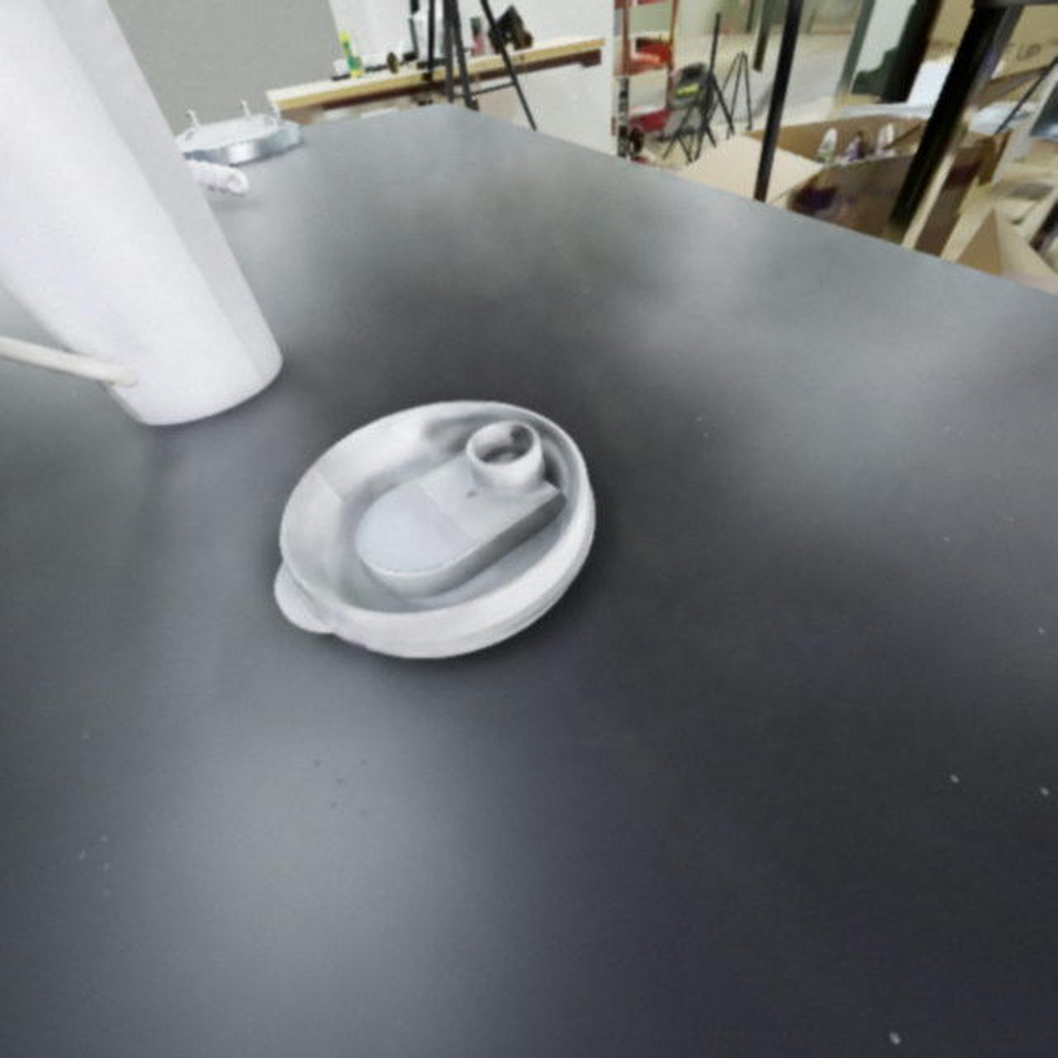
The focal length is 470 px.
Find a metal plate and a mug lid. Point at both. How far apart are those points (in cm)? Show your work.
Metal plate: pixel (242, 133), depth ≈ 65.0 cm
Mug lid: pixel (506, 528), depth ≈ 13.5 cm
Gap in the image plane ≈ 66.6 cm
Depth gap = 65.0 − 13.5 = 51.5 cm
Distance = √(gap in the image plane² + depth gap²) = √(66.6² + 51.5²) = 84.2 cm
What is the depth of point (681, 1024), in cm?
7.5
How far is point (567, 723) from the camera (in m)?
0.107
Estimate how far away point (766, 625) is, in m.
0.118
